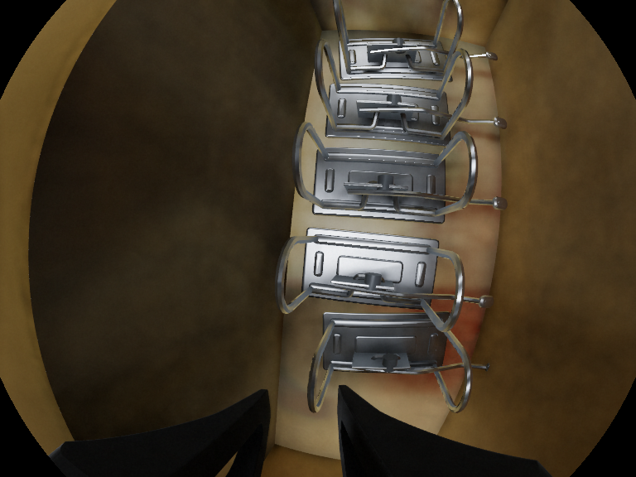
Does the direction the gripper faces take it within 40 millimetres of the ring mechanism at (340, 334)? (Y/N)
Y
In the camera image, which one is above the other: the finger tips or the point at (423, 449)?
The finger tips appear above the point at (423, 449) in the camera image.
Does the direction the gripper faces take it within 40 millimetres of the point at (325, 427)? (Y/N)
N
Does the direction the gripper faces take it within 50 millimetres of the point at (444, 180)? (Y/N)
N
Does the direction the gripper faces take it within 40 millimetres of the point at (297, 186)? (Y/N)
N
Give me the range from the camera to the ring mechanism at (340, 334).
That's 142 millimetres.
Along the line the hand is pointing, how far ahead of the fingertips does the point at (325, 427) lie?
Looks like 67 millimetres.
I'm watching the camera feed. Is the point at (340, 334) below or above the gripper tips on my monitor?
The point at (340, 334) appears above the gripper tips in the photo.
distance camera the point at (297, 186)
That's 93 millimetres.
